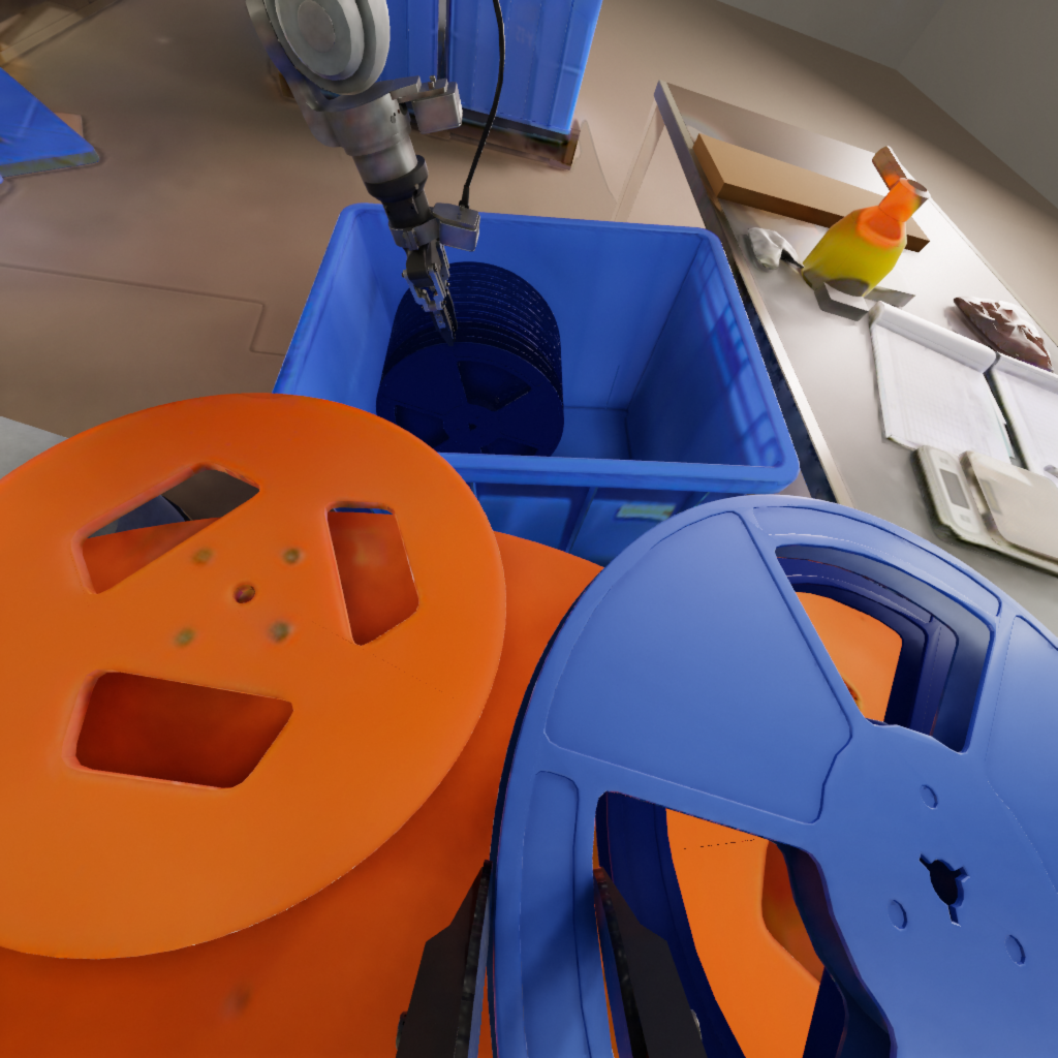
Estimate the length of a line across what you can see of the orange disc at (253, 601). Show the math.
True span ~ 27.6 cm
Endpoints: (253, 392), (253, 925)
Span in the image = 925 - 392 = 533 px
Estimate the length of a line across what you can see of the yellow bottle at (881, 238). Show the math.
True span ~ 10.5 cm
Endpoints: (846, 215), (901, 251)
Span in the image = sqrt((901 - 846)**2 + (251 - 215)**2) = 66 px
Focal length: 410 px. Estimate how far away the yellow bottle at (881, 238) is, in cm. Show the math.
Depth = focal length * true span / span in the image = 410 * 10.5 / 66 = 65.2 cm
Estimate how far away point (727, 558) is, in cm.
19.4
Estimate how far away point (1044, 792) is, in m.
0.175
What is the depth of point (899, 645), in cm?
29.7
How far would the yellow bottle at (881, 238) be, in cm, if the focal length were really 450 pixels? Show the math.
Depth = focal length * true span / span in the image = 450 * 10.5 / 66 = 71.6 cm
